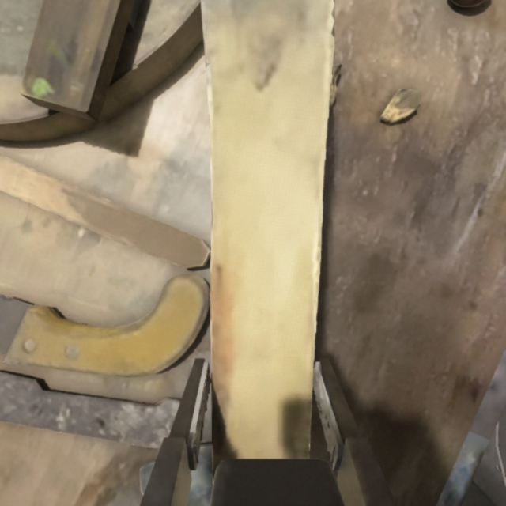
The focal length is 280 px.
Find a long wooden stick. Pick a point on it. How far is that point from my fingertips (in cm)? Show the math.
Where the fingertips would meet: at (261, 372), depth ≈ 13.5 cm
Long wooden stick: at (13, 178), depth ≈ 22.3 cm
Forward = object depth - fingertip depth = 22.3 - 13.5 = 8.8 cm
Right of the fingertips ≈ -19.6 cm
Down from the fingertips ≈ -11.7 cm
Straight-line distance = sqrt(forward^2 + right^2 + down^2) = sqrt(8.8^2 + (-19.6)^2 + (-11.7)^2) = 24.5 cm
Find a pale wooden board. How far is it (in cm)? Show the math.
Location: (282, 106)
Edge pixels: (211, 242), (321, 242)
Size in pixels = 321 - 211 = 110 px
Actual size ≈ 5.1 cm
Distance from the camera = focal length * actual size / size in pixels = 280 * 5.1 / 110 = 13.0 cm
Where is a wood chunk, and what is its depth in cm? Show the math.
Location: (408, 100)
Edge pixels: (391, 99), (411, 113)
Size in pixels = sqrt((411 - 391)^2 + (113 - 99)^2) = 24 px
Actual size ≈ 2.0 cm
Distance from the camera = focal length * actual size / size in pixels = 280 * 2.0 / 24 = 23.3 cm
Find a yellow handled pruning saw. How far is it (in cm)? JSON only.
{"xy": [156, 330], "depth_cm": 21.9}
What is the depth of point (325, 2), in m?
0.129
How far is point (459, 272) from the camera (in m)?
0.241
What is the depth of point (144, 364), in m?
0.219
